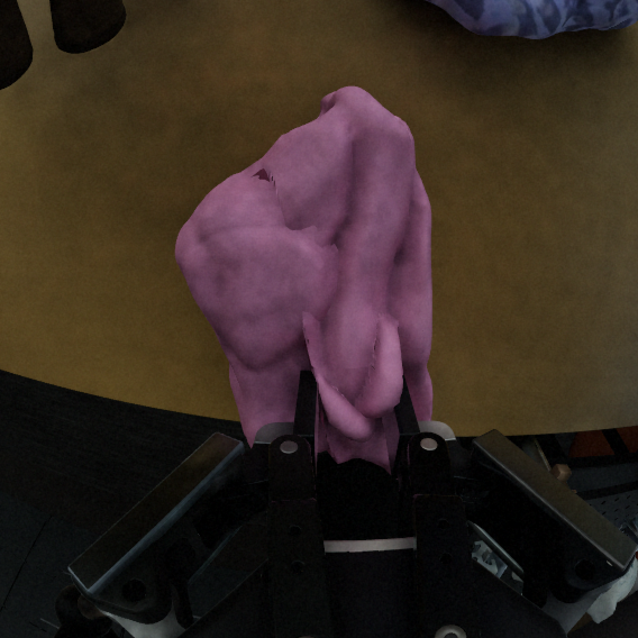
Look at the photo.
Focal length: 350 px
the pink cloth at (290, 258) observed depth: 4.2 inches.
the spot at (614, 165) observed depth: 5.8 inches.
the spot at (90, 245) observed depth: 7.2 inches.
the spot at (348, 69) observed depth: 5.5 inches.
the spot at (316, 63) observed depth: 5.5 inches.
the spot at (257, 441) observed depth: 4.1 inches.
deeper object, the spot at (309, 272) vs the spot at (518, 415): The spot at (518, 415).
